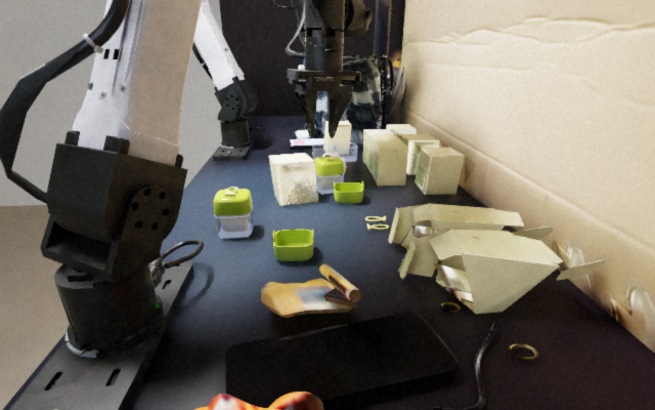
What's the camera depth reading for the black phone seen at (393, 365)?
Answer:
26 cm.
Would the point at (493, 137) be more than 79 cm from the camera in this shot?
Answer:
No.
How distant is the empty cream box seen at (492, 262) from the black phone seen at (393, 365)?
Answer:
13 cm.
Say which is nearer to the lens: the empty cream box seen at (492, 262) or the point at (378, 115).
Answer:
The empty cream box seen at (492, 262).
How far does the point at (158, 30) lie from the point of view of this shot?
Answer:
26 cm.
